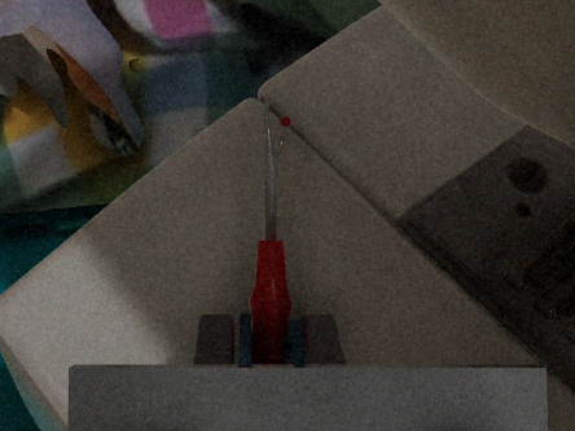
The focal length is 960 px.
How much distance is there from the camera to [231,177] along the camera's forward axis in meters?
0.214

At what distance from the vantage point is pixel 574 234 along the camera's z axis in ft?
0.671

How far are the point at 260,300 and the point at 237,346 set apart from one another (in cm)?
2.7

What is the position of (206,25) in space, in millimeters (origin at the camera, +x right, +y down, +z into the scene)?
(-28, -65, 326)

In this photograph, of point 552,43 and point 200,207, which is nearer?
point 552,43

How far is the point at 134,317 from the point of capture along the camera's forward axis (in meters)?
0.198

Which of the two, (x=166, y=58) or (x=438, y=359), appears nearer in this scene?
(x=438, y=359)

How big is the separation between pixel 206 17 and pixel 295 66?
110 millimetres

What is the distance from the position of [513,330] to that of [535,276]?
0.013 metres

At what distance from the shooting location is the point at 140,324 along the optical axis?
7.75 inches

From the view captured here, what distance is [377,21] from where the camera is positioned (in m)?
0.236

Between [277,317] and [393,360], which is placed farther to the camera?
[393,360]

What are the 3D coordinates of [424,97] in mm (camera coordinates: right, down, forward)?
(32, -27, 224)

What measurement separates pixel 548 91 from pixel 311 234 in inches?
4.23

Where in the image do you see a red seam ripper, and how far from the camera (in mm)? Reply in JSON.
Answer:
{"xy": [268, 299], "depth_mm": 169}

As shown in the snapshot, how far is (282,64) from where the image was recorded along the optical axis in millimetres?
334

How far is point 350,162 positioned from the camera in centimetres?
21.4

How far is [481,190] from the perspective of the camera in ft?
0.695
